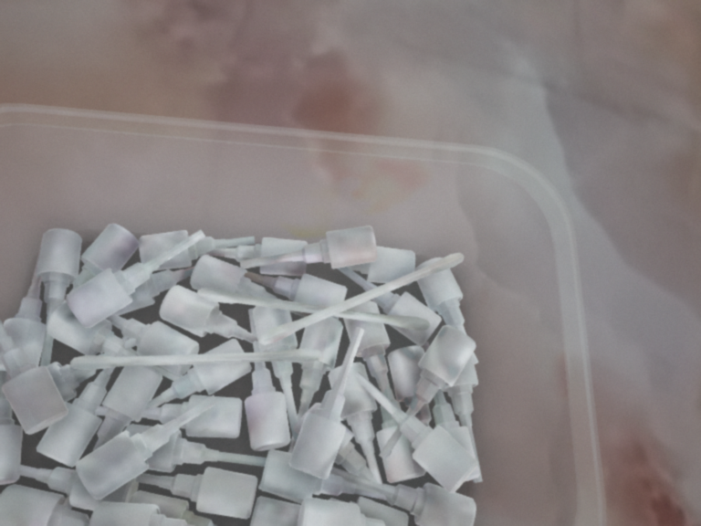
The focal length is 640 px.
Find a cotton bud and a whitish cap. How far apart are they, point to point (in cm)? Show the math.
Cotton bud: at (344, 305), depth: about 19.7 cm
Whitish cap: at (231, 491), depth: about 17.8 cm
Offset in the image plane: about 5.9 cm
Depth offset = 19.7 - 17.8 = 1.9 cm
Straight-line distance = sqrt(offset in the image plane^2 + depth offset^2) = sqrt(5.9^2 + 1.9^2) = 6.2 cm
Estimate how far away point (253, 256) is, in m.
0.210
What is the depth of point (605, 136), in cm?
25.9
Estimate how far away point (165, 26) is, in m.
0.258
